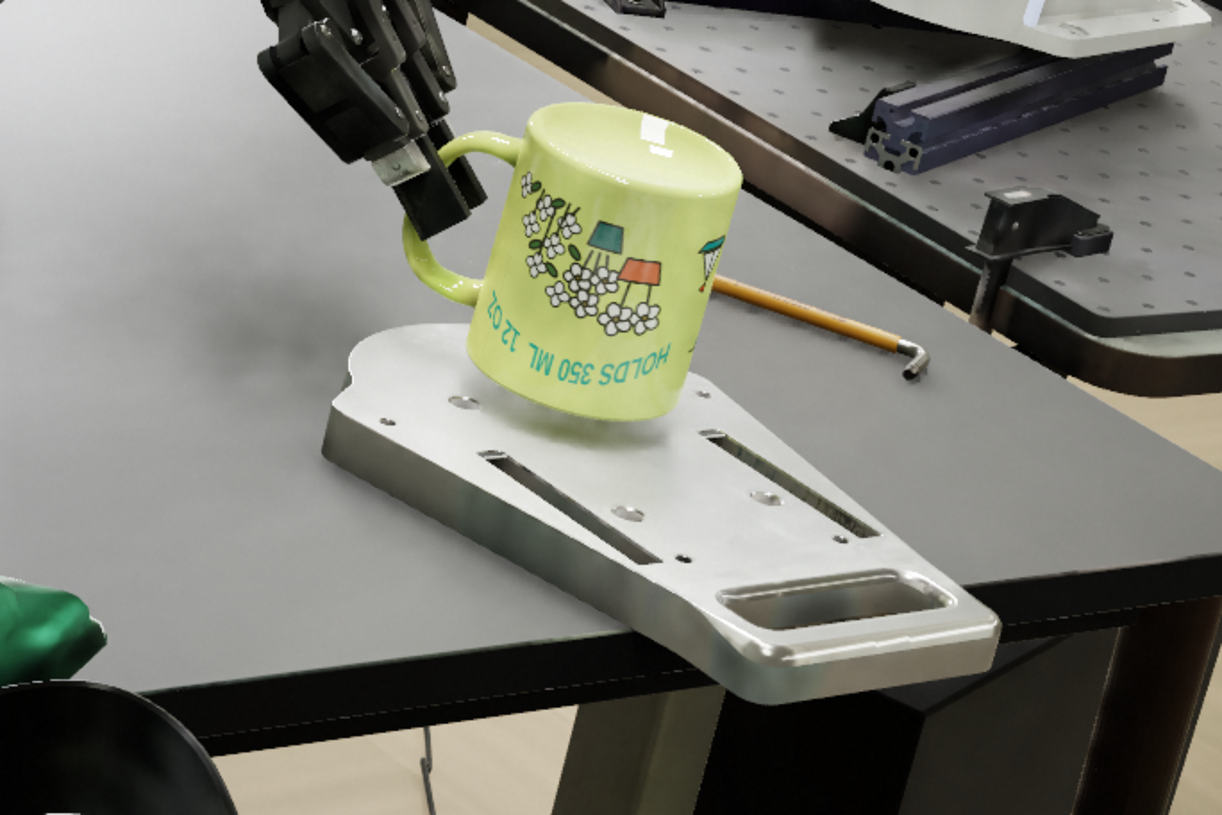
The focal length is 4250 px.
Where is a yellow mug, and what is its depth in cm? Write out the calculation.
Pixel: (613, 297)
Endpoints: (517, 394), (600, 103)
Size in the image = √((600 - 517)² + (394 - 103)²) = 303 px
True size ≈ 12.0 cm
Depth = focal length × true size / size in the image = 4250 × 12.0 / 303 = 168.3 cm
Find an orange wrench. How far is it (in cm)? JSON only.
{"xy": [754, 294], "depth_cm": 187.7}
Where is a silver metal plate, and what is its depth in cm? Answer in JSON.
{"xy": [629, 533], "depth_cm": 154.7}
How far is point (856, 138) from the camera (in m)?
2.094
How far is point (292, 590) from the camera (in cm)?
148.2
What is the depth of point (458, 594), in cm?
151.3
